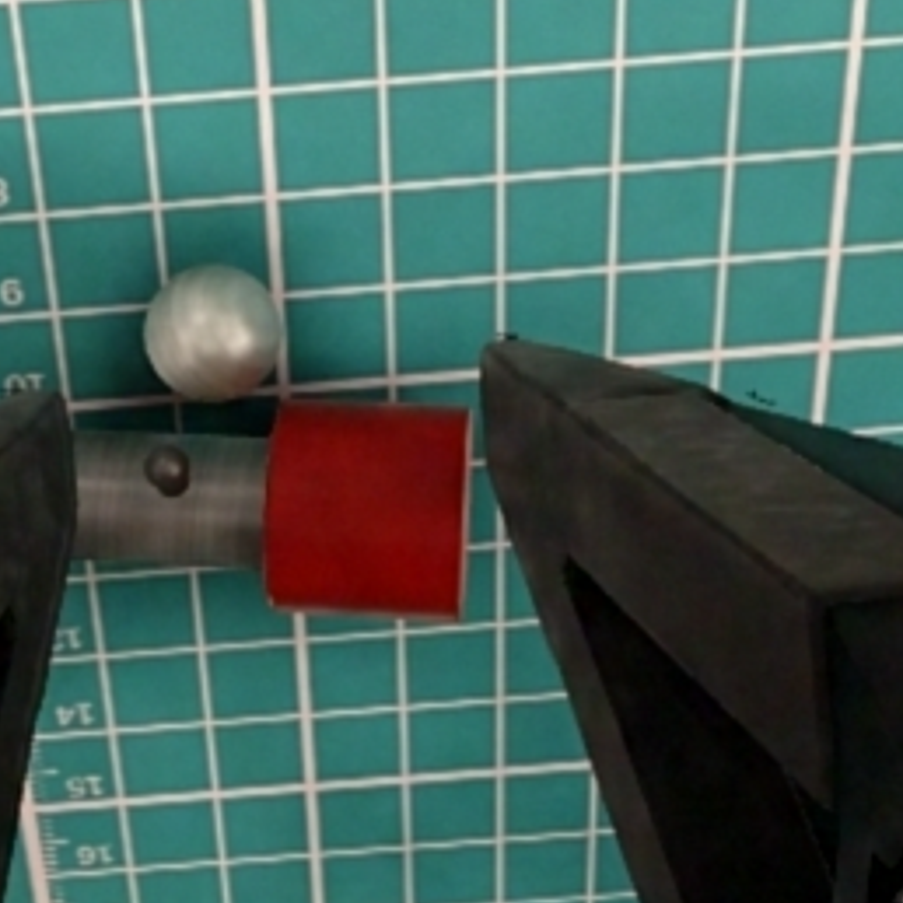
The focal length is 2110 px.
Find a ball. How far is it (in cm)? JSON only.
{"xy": [215, 327], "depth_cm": 17.7}
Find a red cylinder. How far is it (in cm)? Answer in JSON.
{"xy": [397, 537], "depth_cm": 17.9}
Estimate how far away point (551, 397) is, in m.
0.145
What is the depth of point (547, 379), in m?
0.149
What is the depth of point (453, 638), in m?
0.211
